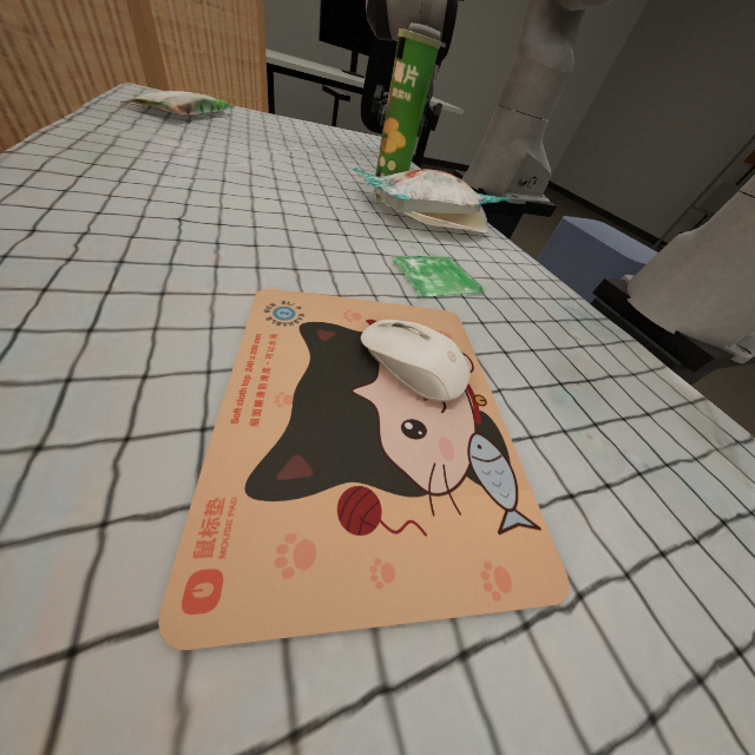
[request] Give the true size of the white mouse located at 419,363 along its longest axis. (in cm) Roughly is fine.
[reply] 10
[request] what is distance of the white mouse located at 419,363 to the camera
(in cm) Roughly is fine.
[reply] 22
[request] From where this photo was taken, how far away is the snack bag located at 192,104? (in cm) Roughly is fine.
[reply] 61
